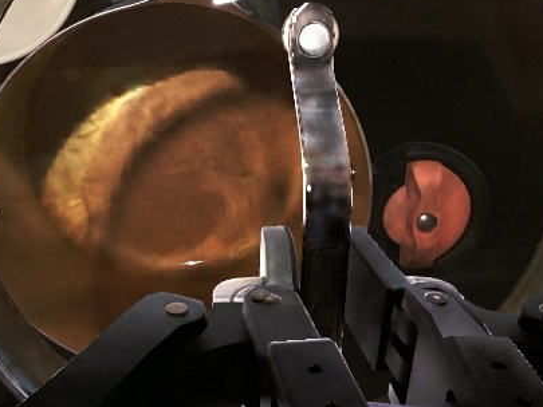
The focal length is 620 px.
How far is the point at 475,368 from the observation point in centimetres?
9.7

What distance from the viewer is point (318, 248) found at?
149mm

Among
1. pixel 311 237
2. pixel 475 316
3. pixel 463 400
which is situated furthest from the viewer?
pixel 311 237

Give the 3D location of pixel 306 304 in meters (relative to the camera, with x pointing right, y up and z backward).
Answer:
(0.009, -0.025, -0.155)

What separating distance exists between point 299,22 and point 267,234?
0.181 feet

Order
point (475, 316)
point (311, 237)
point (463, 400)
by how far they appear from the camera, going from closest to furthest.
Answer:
point (463, 400), point (475, 316), point (311, 237)

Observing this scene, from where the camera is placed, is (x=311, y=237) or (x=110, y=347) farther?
(x=311, y=237)

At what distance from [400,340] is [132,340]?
6.3 centimetres

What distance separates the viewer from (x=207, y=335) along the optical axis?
12.0 cm

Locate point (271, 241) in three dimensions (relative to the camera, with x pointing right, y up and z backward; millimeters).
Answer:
(0, -10, -154)

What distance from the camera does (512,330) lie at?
0.127 meters

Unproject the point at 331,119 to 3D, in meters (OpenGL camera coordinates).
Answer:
(0.015, 0.021, -0.153)

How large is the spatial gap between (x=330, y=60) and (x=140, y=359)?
9.6 cm

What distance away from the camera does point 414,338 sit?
0.128 metres

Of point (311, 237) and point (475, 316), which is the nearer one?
point (475, 316)

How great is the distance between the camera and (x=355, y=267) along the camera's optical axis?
0.504 ft

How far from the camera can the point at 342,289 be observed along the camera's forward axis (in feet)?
0.508

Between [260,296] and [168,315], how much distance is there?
0.020 meters

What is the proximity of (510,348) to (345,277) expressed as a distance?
55 millimetres

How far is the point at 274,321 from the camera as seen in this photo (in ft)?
0.376

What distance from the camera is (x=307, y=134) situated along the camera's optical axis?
15.0 centimetres

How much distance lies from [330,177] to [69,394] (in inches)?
3.11

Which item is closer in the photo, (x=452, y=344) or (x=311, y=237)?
(x=452, y=344)
